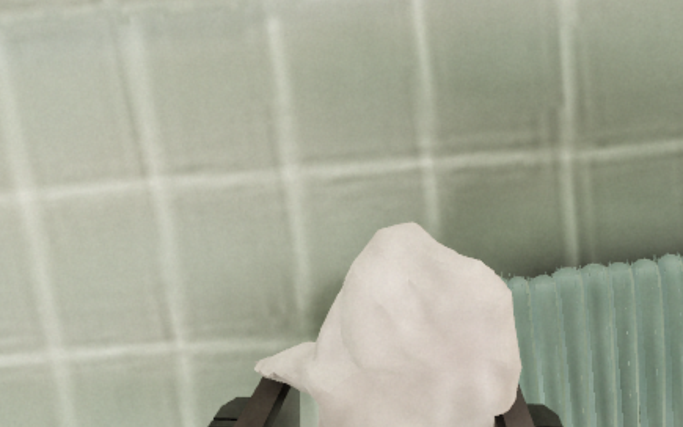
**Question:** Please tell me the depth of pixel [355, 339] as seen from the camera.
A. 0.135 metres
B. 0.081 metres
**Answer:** A

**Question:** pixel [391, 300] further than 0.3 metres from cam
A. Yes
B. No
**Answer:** B

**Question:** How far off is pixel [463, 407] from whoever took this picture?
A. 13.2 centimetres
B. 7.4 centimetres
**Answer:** A

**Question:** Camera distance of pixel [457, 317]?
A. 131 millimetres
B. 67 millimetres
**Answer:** A

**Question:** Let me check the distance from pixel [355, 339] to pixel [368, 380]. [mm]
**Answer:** 8 millimetres

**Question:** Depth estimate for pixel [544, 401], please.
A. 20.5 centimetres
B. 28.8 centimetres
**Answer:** A

